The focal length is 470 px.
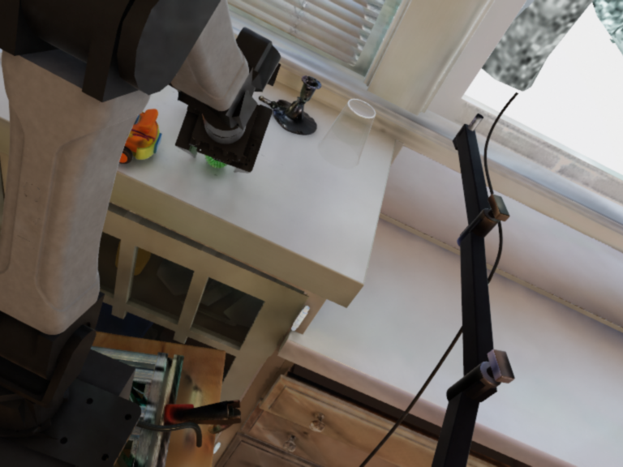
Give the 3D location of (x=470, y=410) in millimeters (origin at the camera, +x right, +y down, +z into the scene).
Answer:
(153, 170, 448)

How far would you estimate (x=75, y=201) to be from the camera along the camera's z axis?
294 millimetres

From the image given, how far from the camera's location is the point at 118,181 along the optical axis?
0.69m

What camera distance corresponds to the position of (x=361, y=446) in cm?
100.4

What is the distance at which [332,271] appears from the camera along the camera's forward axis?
697 millimetres

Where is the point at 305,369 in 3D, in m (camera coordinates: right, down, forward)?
(-0.013, 0.318, 1.096)

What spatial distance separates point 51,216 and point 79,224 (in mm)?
20

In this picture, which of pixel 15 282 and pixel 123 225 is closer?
pixel 15 282

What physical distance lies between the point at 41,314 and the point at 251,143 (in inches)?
16.02

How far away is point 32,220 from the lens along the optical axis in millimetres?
300

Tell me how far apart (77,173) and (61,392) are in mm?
211

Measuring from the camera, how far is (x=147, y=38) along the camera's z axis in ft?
0.76

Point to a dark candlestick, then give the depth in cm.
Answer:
(281, 109), 91.4 cm

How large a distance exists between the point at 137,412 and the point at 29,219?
0.832ft

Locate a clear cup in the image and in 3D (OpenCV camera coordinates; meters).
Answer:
(354, 128), at (0.078, -0.186, 0.829)

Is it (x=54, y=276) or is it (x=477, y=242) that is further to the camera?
(x=477, y=242)

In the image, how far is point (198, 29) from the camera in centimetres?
28.3

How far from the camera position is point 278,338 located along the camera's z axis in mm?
888

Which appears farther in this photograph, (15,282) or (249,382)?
(249,382)
